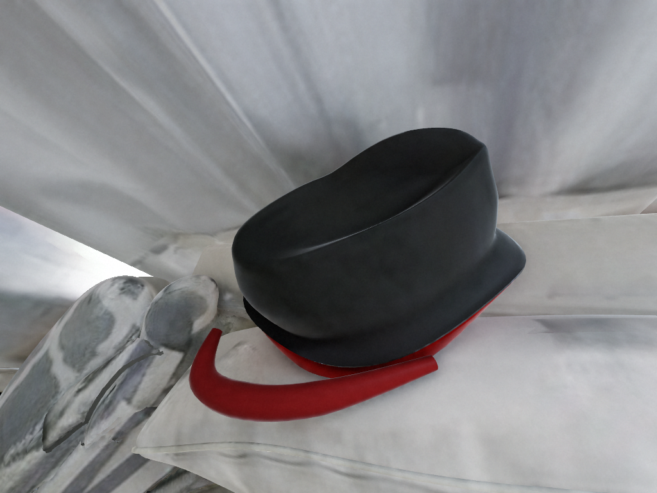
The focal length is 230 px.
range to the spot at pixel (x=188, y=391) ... 23.7 centimetres
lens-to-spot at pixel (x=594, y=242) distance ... 20.7 centimetres
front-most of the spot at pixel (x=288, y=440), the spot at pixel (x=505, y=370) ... The spot at pixel (x=505, y=370)
